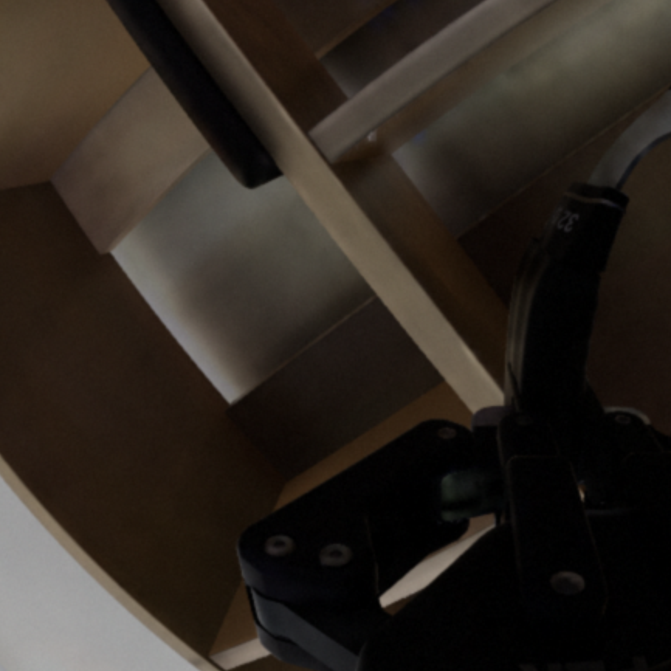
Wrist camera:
(1) How far back from the lens is the surface at 659,58? (in centimetres) Tell me briefly.
Solution: About 39.0 centimeters.
(2) How far back from the lens is the surface at 126,456? (in centimetres) Tell me briefly.
Solution: About 40.5 centimeters.
(3) How far back from the lens is the surface at 273,96? (in centimetres) Tell me briefly.
Solution: About 21.0 centimeters.
(4) How far back from the lens is the surface at 302,89? (in centimetres) Tell me briefly.
Solution: About 27.2 centimeters.
